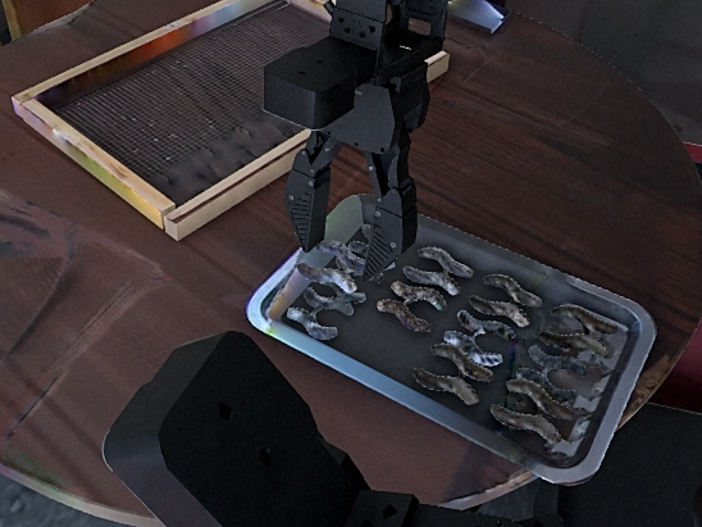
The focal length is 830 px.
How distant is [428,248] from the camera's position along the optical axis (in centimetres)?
78.3

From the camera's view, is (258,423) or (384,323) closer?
(258,423)

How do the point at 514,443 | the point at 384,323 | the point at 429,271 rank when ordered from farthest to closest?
the point at 429,271, the point at 384,323, the point at 514,443

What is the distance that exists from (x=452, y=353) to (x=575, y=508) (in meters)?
0.481

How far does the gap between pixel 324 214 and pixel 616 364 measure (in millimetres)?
267

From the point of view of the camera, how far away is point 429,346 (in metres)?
0.713

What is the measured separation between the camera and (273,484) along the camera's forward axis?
24.7cm

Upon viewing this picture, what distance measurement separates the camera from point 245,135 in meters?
0.916

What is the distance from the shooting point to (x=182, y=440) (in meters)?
0.226

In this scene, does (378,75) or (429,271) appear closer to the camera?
(378,75)

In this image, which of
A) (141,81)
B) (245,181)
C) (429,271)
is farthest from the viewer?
(141,81)

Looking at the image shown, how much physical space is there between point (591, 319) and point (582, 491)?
443mm

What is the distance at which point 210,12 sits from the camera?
1.066 meters

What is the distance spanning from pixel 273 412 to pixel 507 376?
0.470m

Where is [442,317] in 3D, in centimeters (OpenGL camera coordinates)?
(7.8, -4.6, -73.7)

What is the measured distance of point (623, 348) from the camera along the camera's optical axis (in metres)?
0.713

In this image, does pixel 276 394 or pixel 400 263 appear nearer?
pixel 276 394

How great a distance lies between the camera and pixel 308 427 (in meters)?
0.262

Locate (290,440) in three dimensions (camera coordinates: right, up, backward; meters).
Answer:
(-0.019, -0.053, -0.255)

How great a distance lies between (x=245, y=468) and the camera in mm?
240

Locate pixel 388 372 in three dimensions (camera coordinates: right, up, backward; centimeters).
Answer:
(3.0, -8.8, -69.2)

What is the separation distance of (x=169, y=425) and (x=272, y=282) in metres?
0.512

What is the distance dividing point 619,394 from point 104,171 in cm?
52.3
